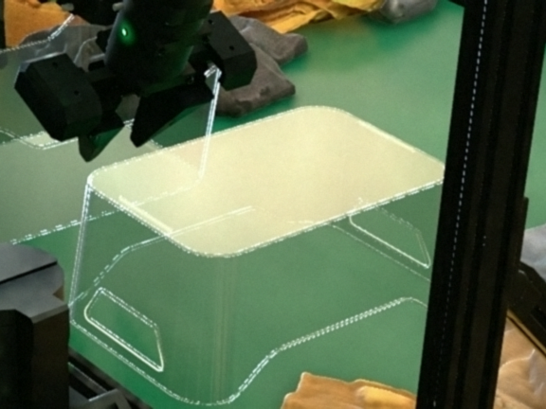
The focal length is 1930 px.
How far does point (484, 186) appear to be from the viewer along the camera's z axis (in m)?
0.934

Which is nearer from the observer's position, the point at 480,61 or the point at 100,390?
the point at 480,61

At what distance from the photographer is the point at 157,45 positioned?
130.7cm

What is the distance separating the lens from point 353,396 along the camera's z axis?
125.4 cm

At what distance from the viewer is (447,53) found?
71.70 inches

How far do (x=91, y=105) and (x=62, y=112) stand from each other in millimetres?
23

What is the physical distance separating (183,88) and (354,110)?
1.063 feet

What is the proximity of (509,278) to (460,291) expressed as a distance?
1.43 inches

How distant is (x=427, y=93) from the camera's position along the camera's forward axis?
5.692ft

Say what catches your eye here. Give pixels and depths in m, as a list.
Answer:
- clear plastic basket (212,271): 1.225 m

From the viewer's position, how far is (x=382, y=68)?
1778 mm

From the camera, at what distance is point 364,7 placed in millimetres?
1843

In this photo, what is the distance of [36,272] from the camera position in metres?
0.805

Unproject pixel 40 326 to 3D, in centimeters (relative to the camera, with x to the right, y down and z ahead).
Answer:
(-9.3, 4.9, 77.3)

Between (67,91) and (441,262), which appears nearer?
(441,262)

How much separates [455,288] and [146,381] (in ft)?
1.256

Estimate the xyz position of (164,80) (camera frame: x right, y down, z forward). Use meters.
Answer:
(-0.076, -0.087, 1.347)

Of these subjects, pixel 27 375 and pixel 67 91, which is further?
pixel 67 91
